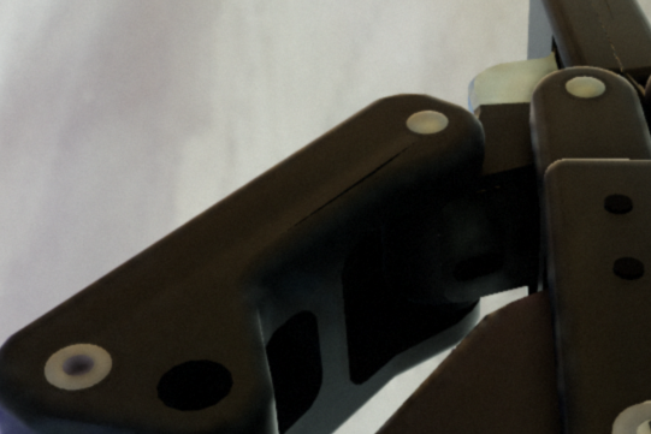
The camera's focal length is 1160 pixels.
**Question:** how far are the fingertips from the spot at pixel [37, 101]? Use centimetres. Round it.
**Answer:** About 43 centimetres from the spot at pixel [37, 101].

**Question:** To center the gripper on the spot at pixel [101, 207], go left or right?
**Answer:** The spot at pixel [101, 207]? left.

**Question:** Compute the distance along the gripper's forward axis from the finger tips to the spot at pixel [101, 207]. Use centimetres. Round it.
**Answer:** 22 centimetres more.

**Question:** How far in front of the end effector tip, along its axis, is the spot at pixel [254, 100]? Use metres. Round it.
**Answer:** Approx. 0.18 metres.

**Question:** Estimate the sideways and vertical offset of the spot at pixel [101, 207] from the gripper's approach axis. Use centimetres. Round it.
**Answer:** Move the gripper 13 centimetres to the left and 17 centimetres down.

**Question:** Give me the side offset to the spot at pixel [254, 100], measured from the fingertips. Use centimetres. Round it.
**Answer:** Something like 6 centimetres to the left.

